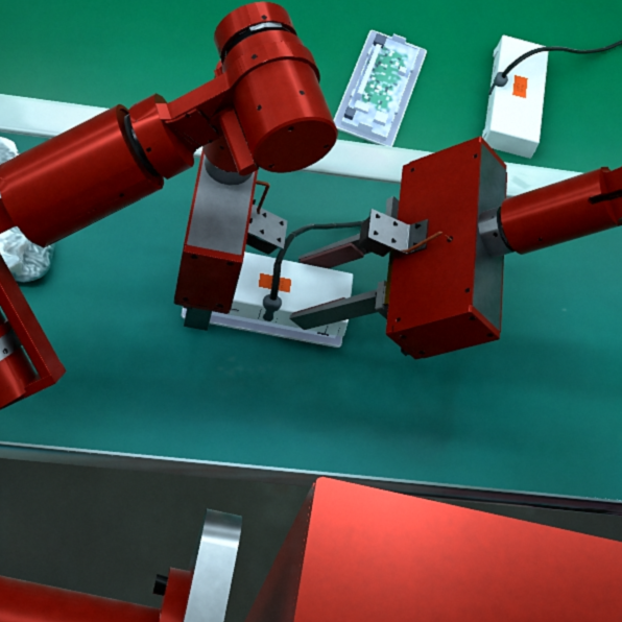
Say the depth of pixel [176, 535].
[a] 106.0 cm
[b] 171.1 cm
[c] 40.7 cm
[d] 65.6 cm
b
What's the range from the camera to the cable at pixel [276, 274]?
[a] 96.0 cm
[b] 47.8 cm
a
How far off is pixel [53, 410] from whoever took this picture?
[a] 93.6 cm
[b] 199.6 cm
a
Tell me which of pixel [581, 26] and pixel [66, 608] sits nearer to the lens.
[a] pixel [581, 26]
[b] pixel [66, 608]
b
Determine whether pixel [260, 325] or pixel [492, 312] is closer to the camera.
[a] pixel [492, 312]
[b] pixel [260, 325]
a
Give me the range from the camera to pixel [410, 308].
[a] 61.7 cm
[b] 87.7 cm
b
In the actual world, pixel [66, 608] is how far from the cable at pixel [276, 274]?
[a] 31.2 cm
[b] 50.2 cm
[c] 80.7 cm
b
